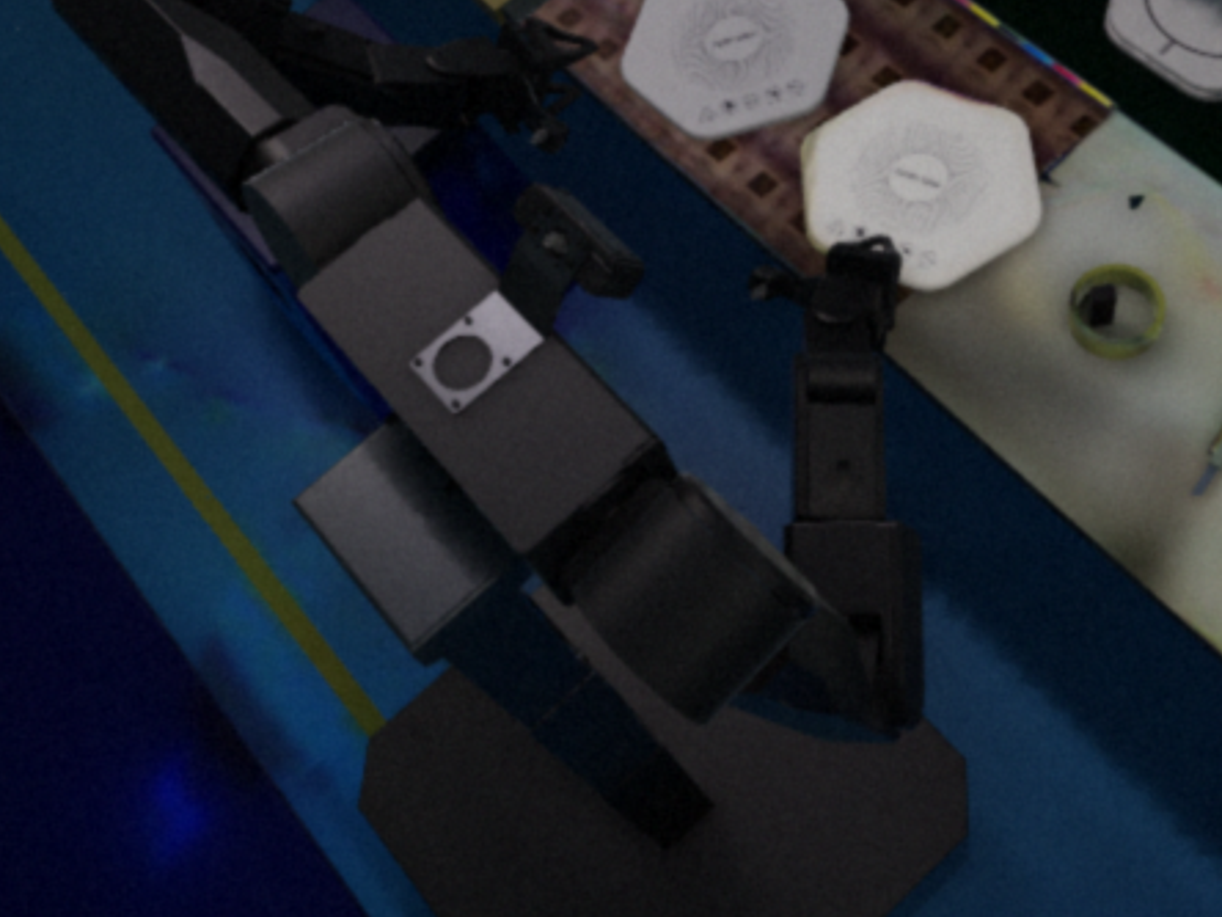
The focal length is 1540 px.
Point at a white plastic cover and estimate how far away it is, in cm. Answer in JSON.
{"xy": [917, 141], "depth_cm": 162.4}
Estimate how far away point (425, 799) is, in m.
1.96
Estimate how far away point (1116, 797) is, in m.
2.06
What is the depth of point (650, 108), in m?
1.72
